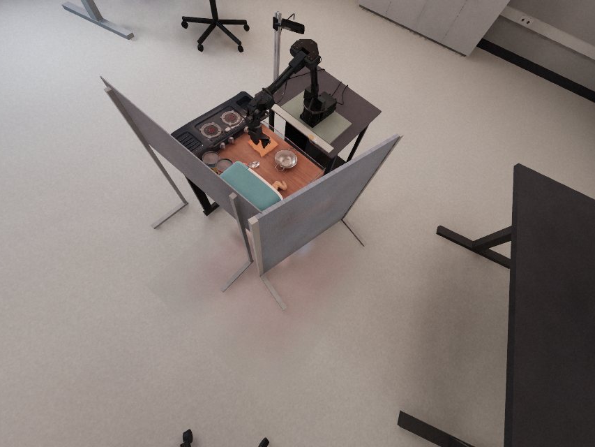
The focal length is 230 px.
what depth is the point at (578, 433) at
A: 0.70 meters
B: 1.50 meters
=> A
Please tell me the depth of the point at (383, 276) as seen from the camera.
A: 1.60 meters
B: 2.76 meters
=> A
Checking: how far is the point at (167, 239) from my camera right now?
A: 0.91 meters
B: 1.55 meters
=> B
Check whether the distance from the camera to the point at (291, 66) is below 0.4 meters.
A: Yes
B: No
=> B
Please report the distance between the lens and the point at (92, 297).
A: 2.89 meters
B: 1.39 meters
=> B
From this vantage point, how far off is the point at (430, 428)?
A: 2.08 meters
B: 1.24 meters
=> B
